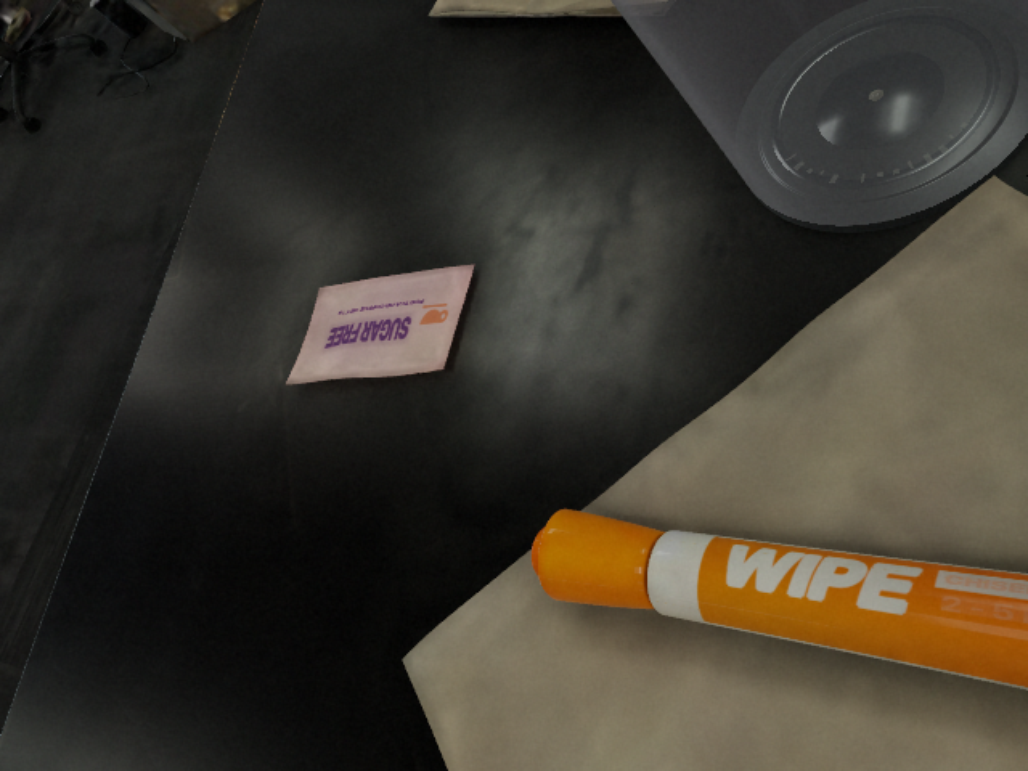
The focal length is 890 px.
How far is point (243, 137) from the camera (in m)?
0.370
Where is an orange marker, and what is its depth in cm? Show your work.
Pixel: (905, 627)
Endpoints: (833, 648), (853, 552)
Size in the image = √((853 - 833)² + (648 - 552)²) = 98 px
Actual size ≈ 1.6 cm
Distance from the camera = focal length × actual size / size in the image = 890 × 1.6 / 98 = 14.5 cm
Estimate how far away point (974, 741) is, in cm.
14.2
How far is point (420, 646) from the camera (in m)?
0.202
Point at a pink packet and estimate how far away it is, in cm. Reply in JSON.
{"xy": [347, 314], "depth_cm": 27.4}
